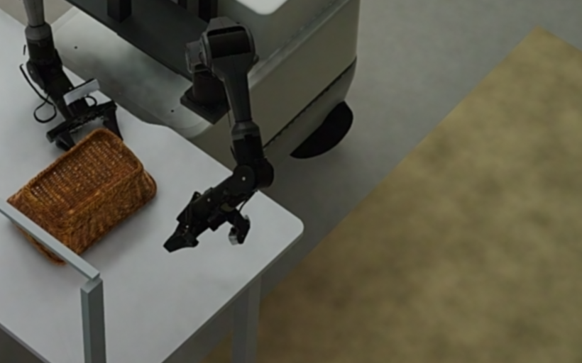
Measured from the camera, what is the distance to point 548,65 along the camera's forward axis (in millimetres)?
5476

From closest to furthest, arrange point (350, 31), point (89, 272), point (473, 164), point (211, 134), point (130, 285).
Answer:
point (89, 272) < point (130, 285) < point (211, 134) < point (350, 31) < point (473, 164)

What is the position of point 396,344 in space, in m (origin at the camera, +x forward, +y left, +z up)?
(4.897, -0.254, -0.394)

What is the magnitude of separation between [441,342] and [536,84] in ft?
2.895

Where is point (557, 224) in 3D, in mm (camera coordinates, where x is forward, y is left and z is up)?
(5146, -675, -109)

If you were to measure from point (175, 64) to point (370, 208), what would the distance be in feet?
3.085

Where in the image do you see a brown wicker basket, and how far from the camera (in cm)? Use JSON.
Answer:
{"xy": [86, 230], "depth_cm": 408.1}

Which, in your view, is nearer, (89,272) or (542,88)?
(89,272)

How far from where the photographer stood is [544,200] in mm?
5192

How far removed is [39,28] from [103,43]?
0.462 meters

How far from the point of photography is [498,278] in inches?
198.13

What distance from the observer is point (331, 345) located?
488.7 centimetres

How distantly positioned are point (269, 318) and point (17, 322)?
1.050 meters

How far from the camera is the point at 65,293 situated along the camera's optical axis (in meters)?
4.045

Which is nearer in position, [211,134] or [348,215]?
[211,134]

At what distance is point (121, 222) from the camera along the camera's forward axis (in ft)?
13.646

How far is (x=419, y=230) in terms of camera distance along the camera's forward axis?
5.112 m

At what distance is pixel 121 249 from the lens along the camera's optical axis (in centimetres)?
411.9
